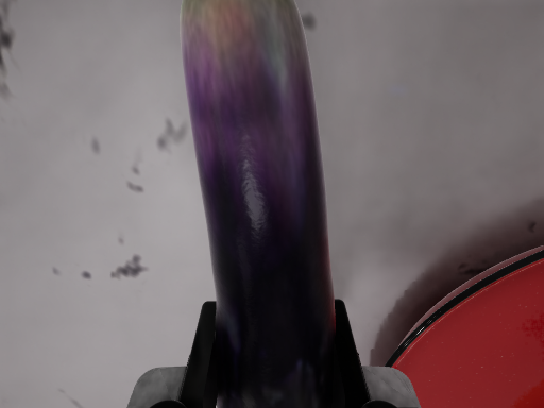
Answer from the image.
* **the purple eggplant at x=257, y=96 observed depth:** 6.6 cm.
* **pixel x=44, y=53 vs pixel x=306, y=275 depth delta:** 5.1 cm.
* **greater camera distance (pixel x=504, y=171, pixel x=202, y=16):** Pixel x=504, y=171.
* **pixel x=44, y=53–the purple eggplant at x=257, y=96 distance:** 11.8 cm.
